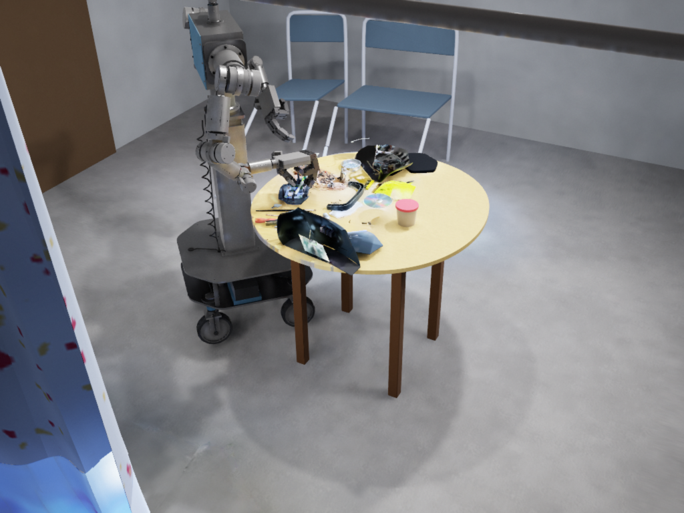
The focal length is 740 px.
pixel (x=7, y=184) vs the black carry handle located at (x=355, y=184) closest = pixel (x=7, y=184)
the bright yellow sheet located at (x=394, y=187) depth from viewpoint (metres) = 3.16
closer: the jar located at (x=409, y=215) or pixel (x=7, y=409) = pixel (x=7, y=409)
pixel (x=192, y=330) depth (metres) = 3.67
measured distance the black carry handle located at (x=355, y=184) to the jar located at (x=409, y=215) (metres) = 0.39
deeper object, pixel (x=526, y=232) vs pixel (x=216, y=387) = pixel (x=526, y=232)
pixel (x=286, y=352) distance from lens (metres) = 3.53
